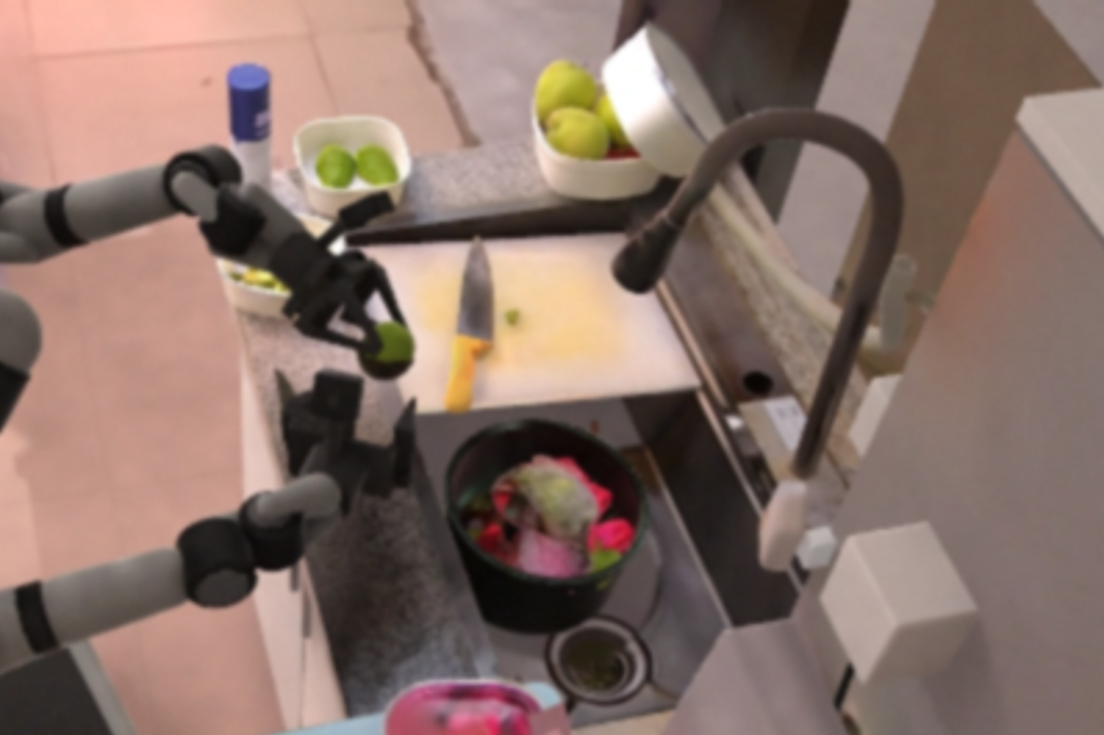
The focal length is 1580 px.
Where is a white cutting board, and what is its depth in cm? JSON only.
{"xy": [564, 331], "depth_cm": 185.0}
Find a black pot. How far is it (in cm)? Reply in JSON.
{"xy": [517, 442], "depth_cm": 183.9}
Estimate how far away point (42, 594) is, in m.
1.354
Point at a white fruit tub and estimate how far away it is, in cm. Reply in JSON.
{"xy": [606, 173], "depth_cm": 191.1}
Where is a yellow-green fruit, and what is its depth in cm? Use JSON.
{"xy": [572, 131], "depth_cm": 188.0}
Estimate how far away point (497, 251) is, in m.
1.920
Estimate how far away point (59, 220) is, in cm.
160.7
